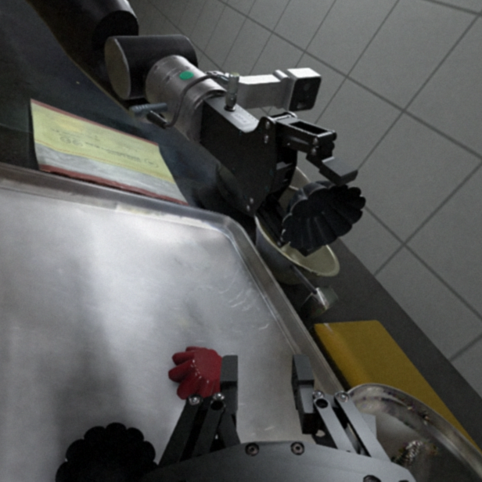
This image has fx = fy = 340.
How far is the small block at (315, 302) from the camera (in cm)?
53.2
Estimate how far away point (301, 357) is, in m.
0.17
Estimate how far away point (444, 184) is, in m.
0.75
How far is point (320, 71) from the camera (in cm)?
108.2
